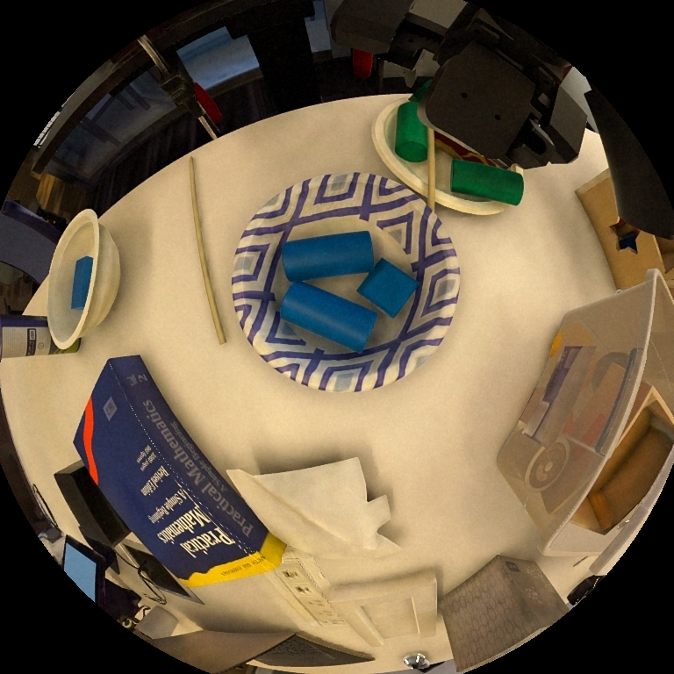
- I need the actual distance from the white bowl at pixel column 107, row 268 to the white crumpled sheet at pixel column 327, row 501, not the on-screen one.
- The direct distance between the white bowl at pixel column 107, row 268 and the white crumpled sheet at pixel column 327, row 501 works out to 11.3 inches.
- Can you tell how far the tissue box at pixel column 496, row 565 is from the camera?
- The z-distance from the camera to the tissue box at pixel column 496, row 565 is 6.3 inches.
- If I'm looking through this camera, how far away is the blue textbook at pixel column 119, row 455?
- The depth of the blue textbook at pixel column 119, row 455 is 6.2 inches.
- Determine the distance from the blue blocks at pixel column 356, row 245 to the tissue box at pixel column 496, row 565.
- The distance separating the blue blocks at pixel column 356, row 245 and the tissue box at pixel column 496, row 565 is roughly 14.9 inches.
